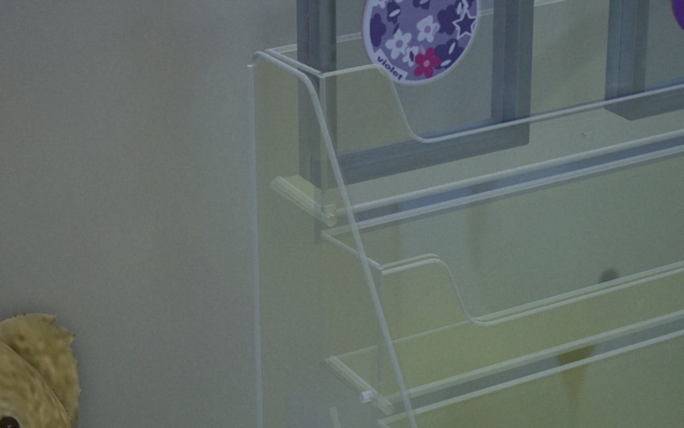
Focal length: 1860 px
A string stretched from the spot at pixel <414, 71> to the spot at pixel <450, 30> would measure two centimetres.
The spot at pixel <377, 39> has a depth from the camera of seventy-six centimetres.
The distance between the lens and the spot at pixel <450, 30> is seventy-eight centimetres.
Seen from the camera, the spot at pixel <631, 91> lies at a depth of eighty-three centimetres.
